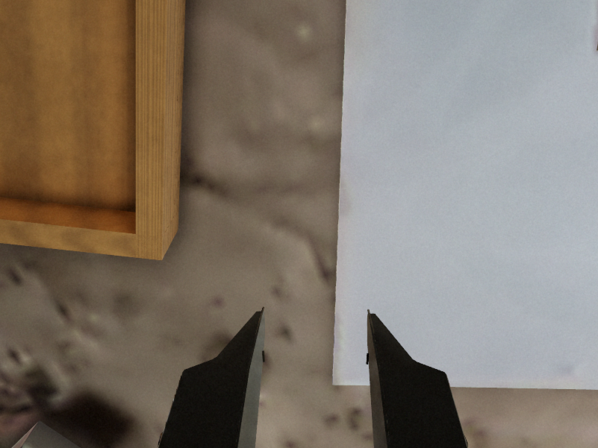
The wooden tray at (151, 103) has a depth from the camera of 0.166 metres.
The distance from the wooden tray at (151, 103) to the spot at pixel (67, 98) is 0.034 metres.
Along the camera's viewing axis, the spot at pixel (581, 290) is 0.208 metres out.
The spot at pixel (220, 358) sits 0.115 metres from the camera.
